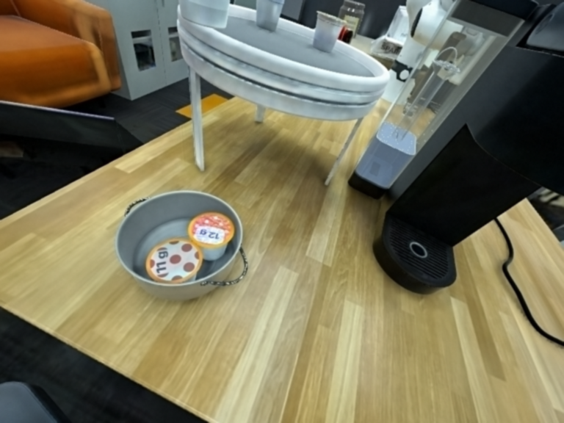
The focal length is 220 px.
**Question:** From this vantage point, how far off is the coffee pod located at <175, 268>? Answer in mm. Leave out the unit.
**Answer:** 212

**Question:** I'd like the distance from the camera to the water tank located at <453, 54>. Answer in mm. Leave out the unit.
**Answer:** 281

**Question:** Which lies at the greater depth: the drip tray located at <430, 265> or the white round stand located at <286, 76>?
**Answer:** drip tray

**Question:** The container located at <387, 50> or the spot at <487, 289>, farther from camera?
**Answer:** container located at <387, 50>

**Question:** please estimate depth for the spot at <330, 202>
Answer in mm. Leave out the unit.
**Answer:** 411

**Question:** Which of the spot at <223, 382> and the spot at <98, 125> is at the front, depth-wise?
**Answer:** spot at <223, 382>

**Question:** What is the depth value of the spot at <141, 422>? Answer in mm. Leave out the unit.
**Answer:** 660

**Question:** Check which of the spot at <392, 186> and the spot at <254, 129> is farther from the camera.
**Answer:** spot at <254, 129>

